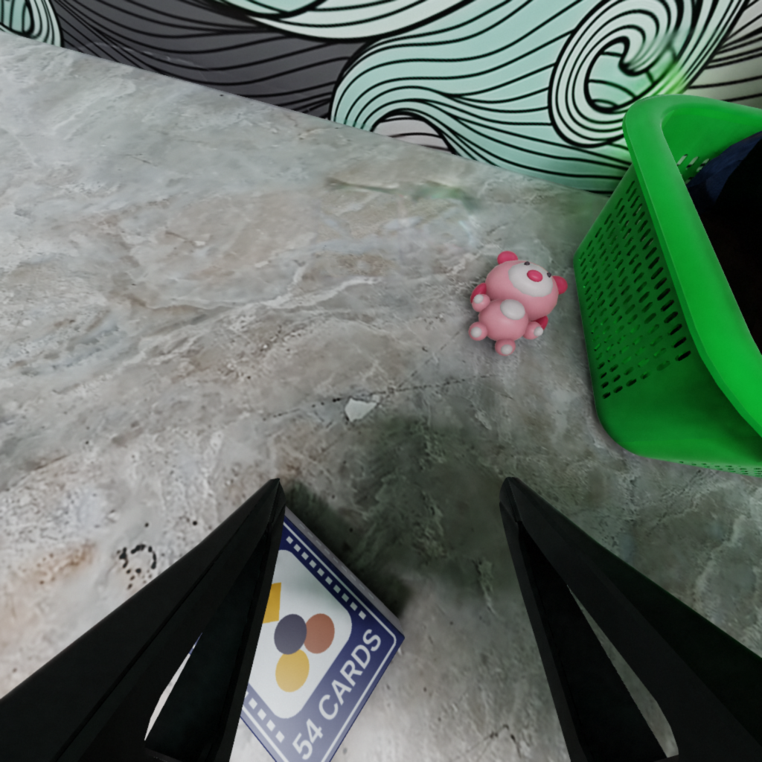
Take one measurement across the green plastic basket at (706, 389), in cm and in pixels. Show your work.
Physical span: about 22.5 cm
Edges: (667, 94), (667, 461)
Span in the image = 461 - 94 = 367 px
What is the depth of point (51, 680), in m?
0.040
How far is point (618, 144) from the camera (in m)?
0.282
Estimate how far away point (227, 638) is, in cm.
7.4
